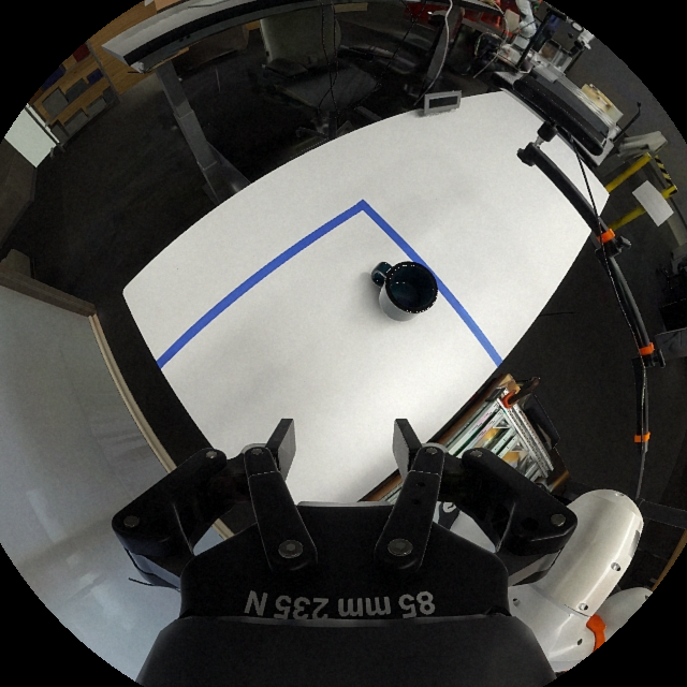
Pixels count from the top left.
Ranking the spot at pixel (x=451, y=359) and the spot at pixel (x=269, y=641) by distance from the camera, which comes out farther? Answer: The spot at pixel (x=451, y=359).
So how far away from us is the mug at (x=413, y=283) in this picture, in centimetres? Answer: 56.5 centimeters.
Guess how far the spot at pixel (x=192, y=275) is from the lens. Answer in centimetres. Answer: 56.8 centimeters.
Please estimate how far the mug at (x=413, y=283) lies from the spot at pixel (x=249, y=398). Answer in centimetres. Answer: 42.2 centimeters.
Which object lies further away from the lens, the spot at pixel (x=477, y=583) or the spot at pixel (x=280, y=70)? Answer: The spot at pixel (x=280, y=70).
